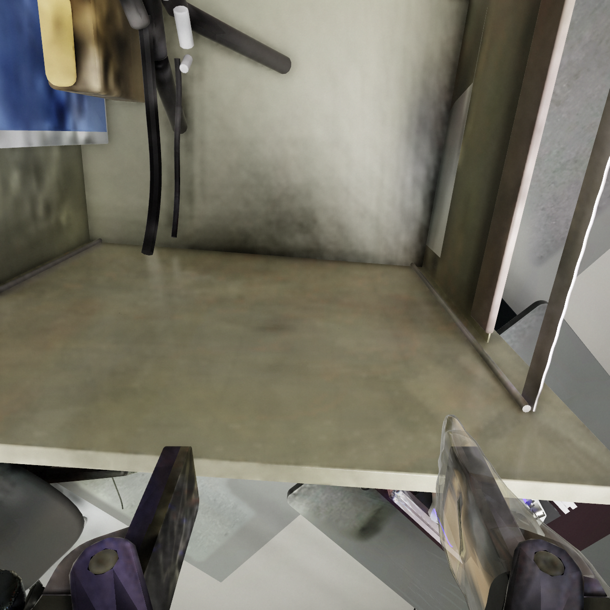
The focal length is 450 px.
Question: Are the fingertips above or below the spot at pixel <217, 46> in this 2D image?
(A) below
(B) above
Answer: A

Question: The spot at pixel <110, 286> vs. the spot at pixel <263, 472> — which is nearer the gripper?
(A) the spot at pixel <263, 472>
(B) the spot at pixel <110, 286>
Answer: A

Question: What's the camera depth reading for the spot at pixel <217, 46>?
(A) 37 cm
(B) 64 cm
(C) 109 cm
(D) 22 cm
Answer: A

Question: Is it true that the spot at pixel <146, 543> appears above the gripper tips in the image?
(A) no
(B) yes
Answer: A

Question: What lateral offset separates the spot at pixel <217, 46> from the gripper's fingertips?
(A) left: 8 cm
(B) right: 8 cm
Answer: A

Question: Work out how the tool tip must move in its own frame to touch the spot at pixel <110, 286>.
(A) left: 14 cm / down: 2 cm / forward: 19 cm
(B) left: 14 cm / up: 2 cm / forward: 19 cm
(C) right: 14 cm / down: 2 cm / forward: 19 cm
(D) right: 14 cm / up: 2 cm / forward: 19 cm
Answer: A

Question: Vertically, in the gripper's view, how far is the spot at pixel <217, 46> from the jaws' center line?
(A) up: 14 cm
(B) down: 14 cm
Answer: A

